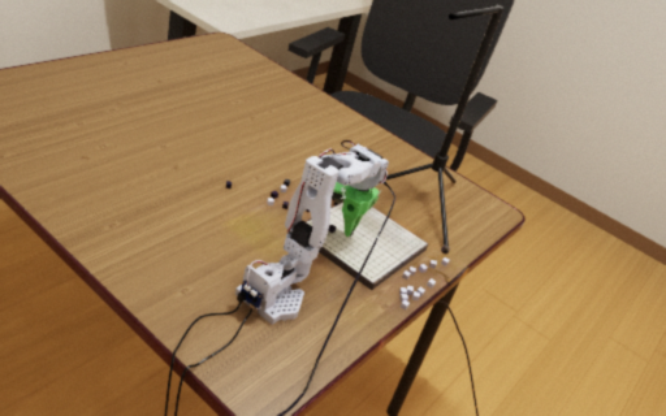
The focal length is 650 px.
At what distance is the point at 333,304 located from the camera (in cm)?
109.7

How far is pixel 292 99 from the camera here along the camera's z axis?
5.466ft

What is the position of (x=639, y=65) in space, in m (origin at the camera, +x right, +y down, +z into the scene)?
(1.255, -0.583, 2.671)

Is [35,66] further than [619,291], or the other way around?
[619,291]

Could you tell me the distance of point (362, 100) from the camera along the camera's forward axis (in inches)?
93.85

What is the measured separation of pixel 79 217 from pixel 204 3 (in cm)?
120.1

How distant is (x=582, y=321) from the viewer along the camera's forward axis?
242.1 centimetres

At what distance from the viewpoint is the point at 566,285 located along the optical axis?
2.582 m

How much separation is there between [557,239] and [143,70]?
1.954 meters

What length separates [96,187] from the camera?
1.201m

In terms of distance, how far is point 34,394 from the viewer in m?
1.671

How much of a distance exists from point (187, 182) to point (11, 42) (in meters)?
1.244

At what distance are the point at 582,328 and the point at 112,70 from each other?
1.832 metres

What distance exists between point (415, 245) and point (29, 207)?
698 mm

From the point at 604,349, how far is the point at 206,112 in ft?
5.470

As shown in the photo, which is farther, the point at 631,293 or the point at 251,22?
the point at 631,293

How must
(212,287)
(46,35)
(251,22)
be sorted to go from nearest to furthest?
(212,287), (251,22), (46,35)

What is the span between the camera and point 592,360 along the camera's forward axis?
226.2cm

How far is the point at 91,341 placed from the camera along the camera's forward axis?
1.845 meters

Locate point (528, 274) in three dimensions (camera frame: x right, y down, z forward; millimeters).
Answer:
(775, 265, 2580)

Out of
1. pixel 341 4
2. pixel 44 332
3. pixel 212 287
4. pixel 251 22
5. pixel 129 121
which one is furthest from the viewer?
pixel 341 4

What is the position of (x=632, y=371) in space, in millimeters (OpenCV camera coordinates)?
(1043, 568, 2267)

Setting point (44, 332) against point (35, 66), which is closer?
point (35, 66)
